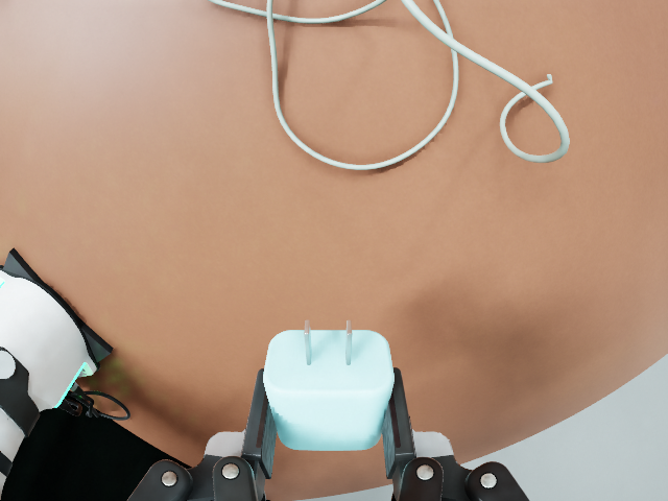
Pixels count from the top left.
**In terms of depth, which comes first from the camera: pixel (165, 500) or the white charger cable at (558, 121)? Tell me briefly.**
Closer: pixel (165, 500)

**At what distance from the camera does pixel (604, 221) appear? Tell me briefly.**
Depth: 236 millimetres.

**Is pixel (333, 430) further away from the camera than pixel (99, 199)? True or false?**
False

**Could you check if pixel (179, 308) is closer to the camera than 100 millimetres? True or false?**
False

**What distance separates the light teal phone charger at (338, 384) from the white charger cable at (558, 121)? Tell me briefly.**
approx 112 millimetres

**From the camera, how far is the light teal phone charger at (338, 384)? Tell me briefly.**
Depth: 95 millimetres.

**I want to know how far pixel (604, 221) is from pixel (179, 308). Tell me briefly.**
About 415 millimetres apart.

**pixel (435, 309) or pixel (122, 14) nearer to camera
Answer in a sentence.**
Pixel (122, 14) is closest.

